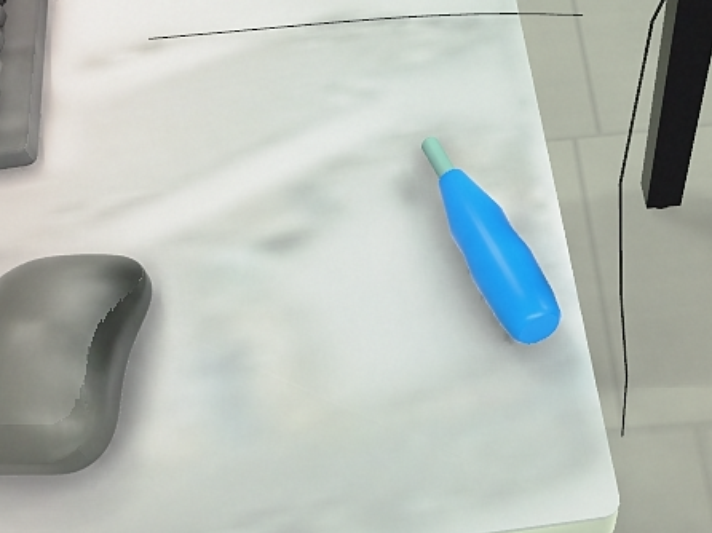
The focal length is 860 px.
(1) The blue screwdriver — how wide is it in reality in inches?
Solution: 0.9 in
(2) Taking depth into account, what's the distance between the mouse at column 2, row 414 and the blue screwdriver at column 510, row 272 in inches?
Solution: 7.2 in
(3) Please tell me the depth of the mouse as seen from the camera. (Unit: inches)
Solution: 11.6 in
